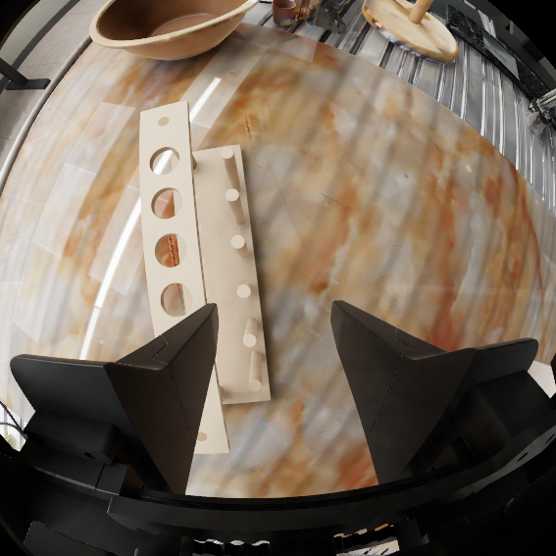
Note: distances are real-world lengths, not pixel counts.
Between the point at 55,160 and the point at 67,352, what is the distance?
22.7 centimetres

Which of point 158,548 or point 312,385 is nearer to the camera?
point 158,548

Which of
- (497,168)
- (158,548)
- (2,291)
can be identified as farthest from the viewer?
(497,168)

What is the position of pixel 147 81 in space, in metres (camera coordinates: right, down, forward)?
(-0.139, -0.232, 0.223)

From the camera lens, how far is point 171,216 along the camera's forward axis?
225 mm

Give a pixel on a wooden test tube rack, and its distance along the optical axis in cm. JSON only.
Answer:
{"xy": [218, 199], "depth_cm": 22.0}

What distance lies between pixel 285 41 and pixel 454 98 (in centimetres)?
23.1

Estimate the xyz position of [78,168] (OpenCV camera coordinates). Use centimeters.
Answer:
(-21.1, -12.8, 21.7)

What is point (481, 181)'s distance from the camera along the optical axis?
252mm

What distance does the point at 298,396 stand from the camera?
0.23 meters

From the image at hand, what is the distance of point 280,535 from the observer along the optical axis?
24 millimetres

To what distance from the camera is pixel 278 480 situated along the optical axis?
0.755ft

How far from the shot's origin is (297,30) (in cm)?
23.8

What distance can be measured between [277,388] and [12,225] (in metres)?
0.37

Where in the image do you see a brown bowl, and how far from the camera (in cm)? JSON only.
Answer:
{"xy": [157, 26], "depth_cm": 21.8}

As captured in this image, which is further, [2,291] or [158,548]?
[2,291]

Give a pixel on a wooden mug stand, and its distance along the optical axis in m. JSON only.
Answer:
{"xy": [391, 38], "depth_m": 0.241}

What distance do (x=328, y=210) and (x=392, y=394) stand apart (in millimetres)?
196

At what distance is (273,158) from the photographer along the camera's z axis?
0.23m

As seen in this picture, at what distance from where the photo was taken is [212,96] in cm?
22.9
